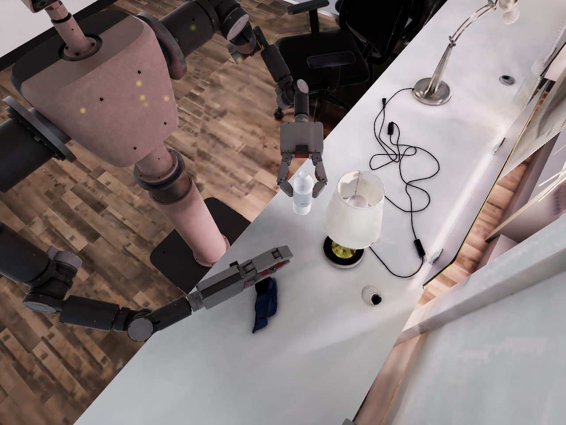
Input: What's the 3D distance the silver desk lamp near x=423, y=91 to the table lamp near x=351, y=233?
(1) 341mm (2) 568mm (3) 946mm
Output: 3
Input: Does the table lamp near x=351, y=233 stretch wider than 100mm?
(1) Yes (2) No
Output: 1
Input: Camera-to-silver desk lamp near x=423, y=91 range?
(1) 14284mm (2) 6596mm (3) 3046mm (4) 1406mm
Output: 4
